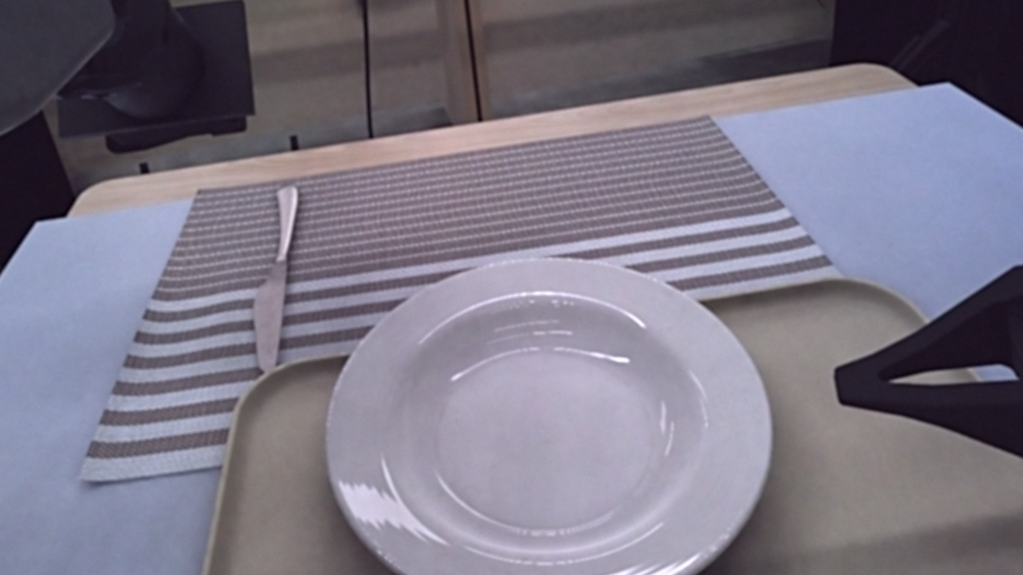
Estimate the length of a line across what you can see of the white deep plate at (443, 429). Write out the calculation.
Actual span ≈ 20.5 cm
Edges: (325, 427), (772, 427)
Span in pixels = 772 - 325 = 447 px
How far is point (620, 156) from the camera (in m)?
0.611
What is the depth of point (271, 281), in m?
0.520
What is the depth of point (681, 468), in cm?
33.7
